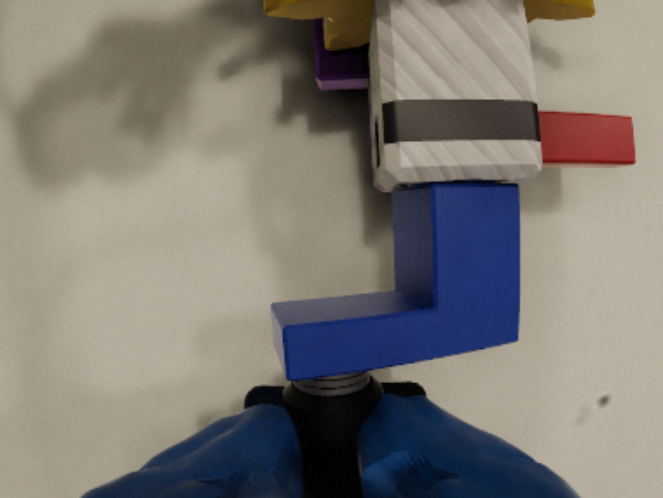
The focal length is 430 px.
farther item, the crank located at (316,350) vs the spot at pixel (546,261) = spot at pixel (546,261)
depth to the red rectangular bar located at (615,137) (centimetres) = 6.9
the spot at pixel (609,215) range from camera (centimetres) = 10.2
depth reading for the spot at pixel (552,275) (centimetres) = 10.5
